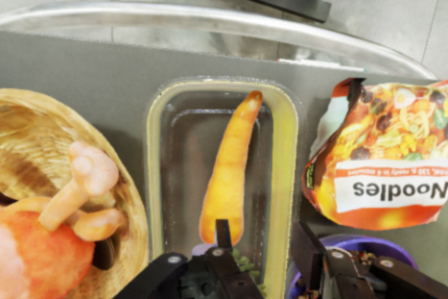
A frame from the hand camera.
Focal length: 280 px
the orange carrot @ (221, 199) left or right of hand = left
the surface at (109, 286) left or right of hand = left
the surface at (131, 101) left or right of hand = left
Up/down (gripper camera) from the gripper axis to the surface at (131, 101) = up
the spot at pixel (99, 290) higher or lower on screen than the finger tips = lower
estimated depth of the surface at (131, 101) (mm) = 241
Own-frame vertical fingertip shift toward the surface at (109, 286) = down
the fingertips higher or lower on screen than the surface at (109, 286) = higher
